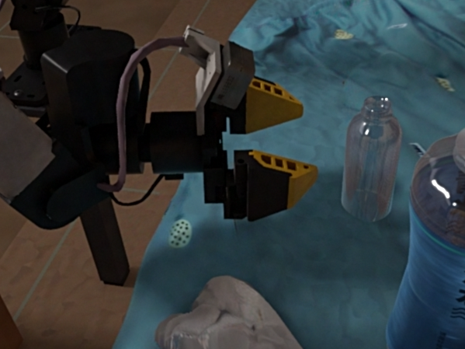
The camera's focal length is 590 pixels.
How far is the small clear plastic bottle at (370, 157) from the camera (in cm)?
54.7
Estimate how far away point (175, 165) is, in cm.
51.9
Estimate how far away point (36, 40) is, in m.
0.76
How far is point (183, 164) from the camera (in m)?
0.52
